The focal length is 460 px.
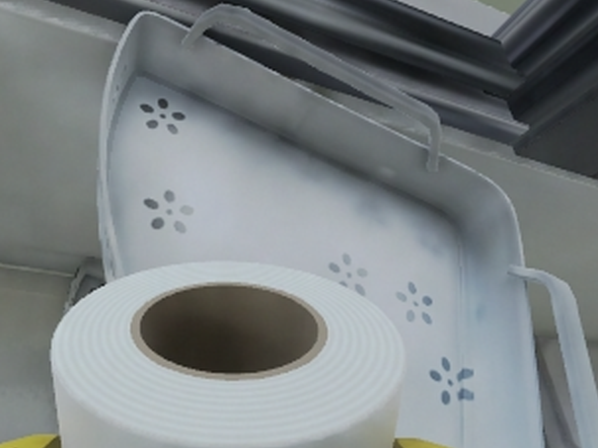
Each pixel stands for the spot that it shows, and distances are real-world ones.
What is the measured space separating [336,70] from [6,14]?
163mm

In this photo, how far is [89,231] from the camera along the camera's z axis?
38.3 centimetres

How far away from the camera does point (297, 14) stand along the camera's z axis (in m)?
0.26

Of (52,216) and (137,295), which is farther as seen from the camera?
(52,216)

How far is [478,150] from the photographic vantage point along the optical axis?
34.1cm

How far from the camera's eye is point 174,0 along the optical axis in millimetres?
237

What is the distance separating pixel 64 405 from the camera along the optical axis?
6.4cm

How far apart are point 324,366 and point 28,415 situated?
415mm

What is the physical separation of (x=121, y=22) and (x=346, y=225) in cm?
16.2

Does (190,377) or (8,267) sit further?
(8,267)

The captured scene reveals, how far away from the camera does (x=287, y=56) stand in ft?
0.88

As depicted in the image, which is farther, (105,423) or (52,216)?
(52,216)

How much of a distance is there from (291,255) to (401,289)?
66mm

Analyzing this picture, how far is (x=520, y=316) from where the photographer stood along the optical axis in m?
0.24

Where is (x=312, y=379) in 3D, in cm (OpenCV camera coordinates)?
(0.2, 2.4, 7.1)

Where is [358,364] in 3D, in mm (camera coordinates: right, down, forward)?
(9, 23, 76)

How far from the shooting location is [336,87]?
293mm
